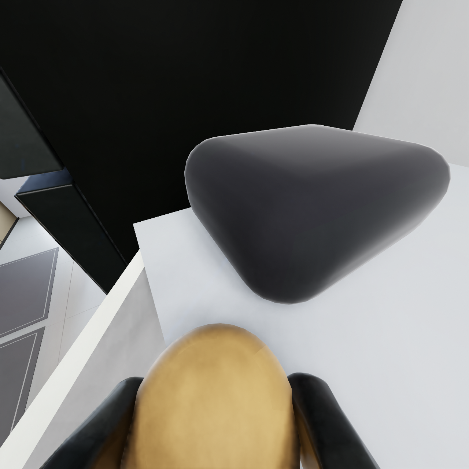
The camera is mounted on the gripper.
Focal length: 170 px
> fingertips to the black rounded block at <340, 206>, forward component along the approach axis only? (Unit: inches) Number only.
0.7
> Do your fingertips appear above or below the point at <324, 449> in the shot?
above
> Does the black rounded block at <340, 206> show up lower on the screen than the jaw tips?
no
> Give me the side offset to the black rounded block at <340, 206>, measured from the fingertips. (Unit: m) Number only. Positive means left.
-0.055
